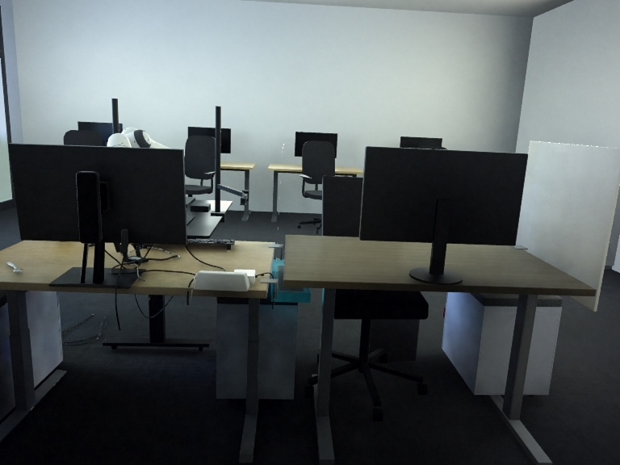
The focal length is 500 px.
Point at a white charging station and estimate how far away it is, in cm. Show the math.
Position in the image: (236, 282)
Edge pixels: (195, 279), (249, 282)
Size in pixels = √((249 − 195)² + (282 − 279)²) = 54 px
True size ≈ 19.0 cm
Depth = focal length × true size / size in pixels = 500 × 19.0 / 54 = 175.9 cm
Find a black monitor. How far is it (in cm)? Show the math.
Position in the image: (139, 190)
Edge pixels: (17, 215), (186, 215)
Size in pixels = 186 − 17 = 169 px
True size ≈ 61.4 cm
Depth = focal length × true size / size in pixels = 500 × 61.4 / 169 = 181.7 cm
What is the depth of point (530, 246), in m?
2.396
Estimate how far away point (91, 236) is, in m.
1.715
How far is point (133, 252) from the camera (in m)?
2.205
